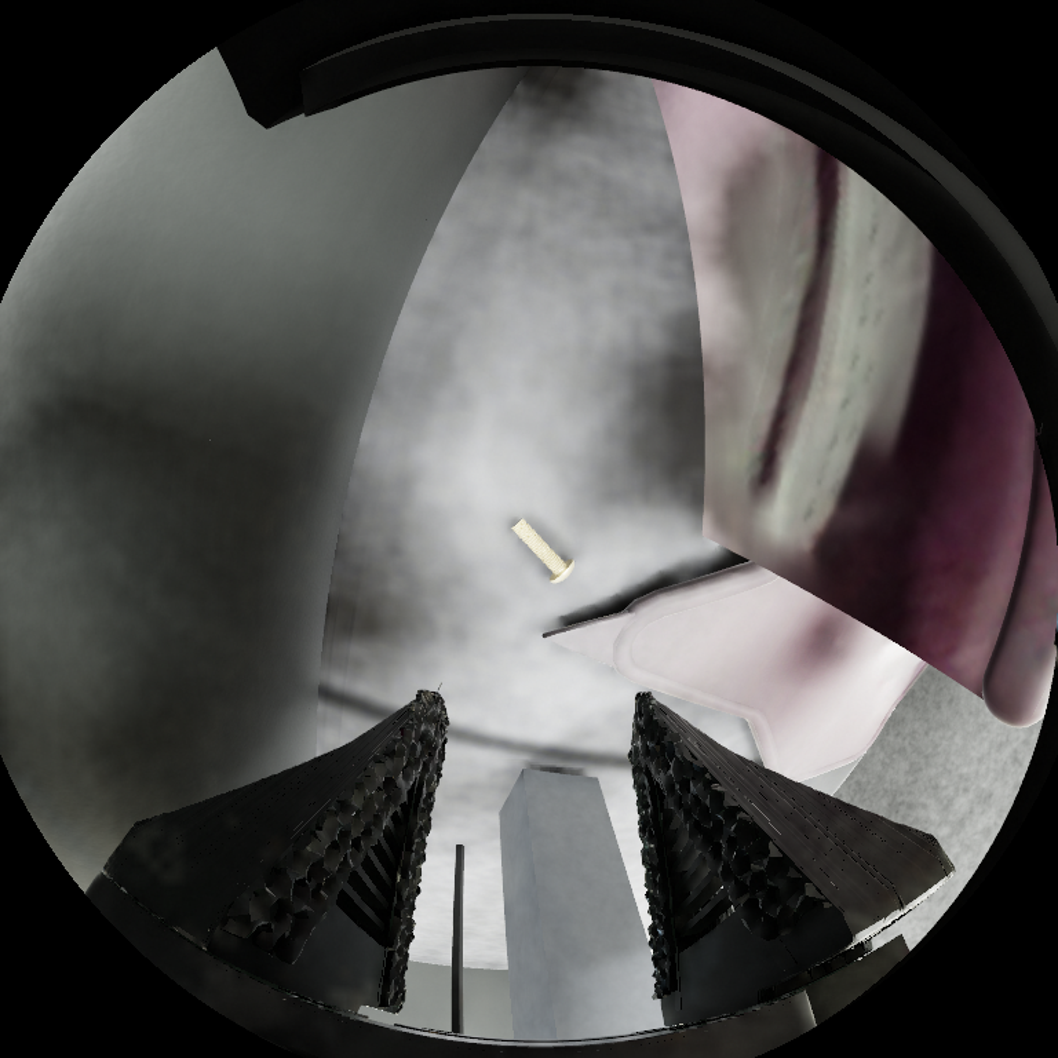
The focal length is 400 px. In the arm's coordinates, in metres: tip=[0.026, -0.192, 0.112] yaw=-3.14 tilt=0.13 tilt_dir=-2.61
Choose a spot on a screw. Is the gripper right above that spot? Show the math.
Screw: at (551, 557)
Spot straight below the gripper: (520, 602)
Gap right in the picture ≈ 0.011 m
Gap up in the picture ≈ 0.022 m
Picture right, in the arm's axes = (cos(yaw), sin(yaw)) = (cos(-3.14), sin(-3.14)) = (-1.000, -0.002)
Picture up, in the arm's axes = (-sin(yaw), cos(yaw)) = (0.002, -1.000)
Move = gap right × picture right + gap up × picture up = 0.011 × (-1.000, -0.002) + 0.022 × (0.002, -1.000) = (-0.011, -0.022) m
New position = tip + move = (0.026, -0.192) + (-0.011, -0.022) = (0.015, -0.214) m
Length of the move = √((-0.011)² + (-0.022)²) = 0.025 m
Lined up (within 0.02 m)? 0.025 ≥ 0.02, so no
